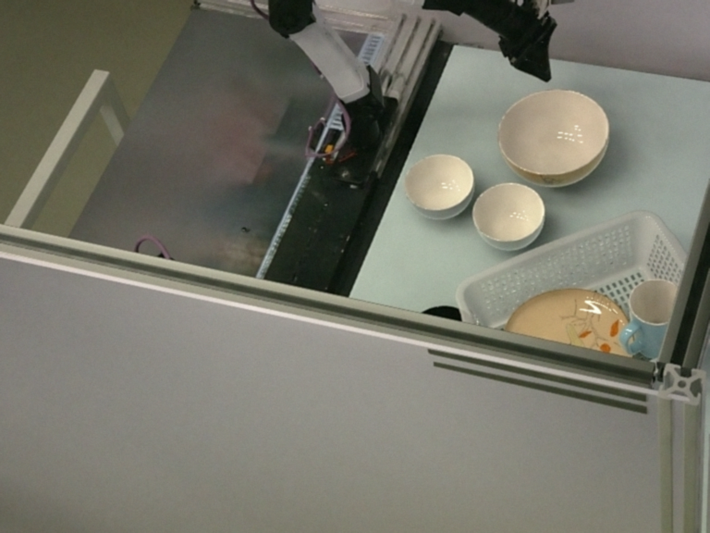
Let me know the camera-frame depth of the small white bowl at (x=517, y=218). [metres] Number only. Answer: 2.38
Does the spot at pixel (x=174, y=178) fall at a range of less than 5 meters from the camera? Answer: Yes
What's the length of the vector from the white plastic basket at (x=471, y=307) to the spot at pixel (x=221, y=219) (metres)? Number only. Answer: 0.53
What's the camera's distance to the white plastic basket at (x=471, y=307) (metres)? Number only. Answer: 2.22
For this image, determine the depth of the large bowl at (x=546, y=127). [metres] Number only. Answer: 2.47
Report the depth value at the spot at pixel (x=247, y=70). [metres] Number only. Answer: 2.71
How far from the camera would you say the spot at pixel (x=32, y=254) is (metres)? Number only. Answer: 1.23
